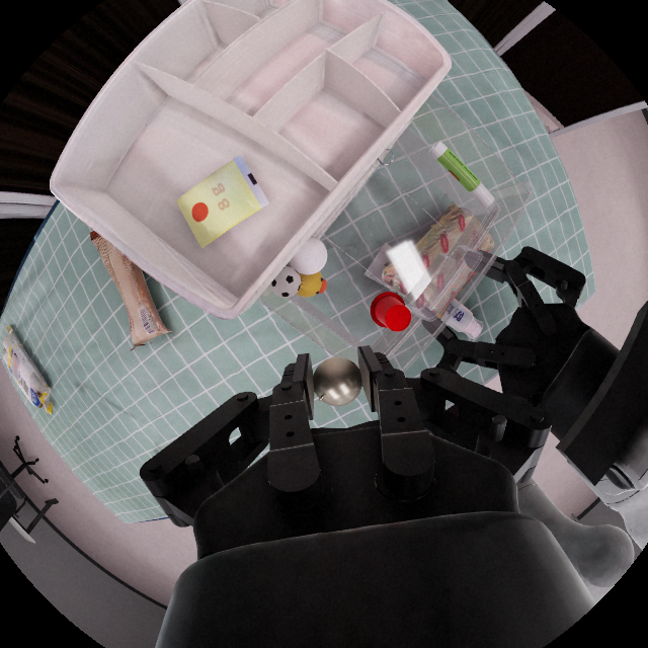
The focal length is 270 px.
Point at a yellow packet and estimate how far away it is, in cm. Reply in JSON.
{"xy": [206, 212], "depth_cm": 13.9}
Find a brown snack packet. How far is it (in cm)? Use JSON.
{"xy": [129, 285], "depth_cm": 30.0}
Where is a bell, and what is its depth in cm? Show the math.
Location: (342, 386)
Edge pixels: (337, 356), (337, 406)
Apparent size = 406 - 356 = 50 px
Physical size ~ 2.8 cm
Depth = focal length * physical size / apparent size = 270 * 2.8 / 50 = 15.1 cm
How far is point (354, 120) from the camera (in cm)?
13.5
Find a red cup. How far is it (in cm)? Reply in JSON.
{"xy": [385, 312], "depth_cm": 19.4}
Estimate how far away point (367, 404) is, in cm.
39.8
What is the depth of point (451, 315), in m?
0.174
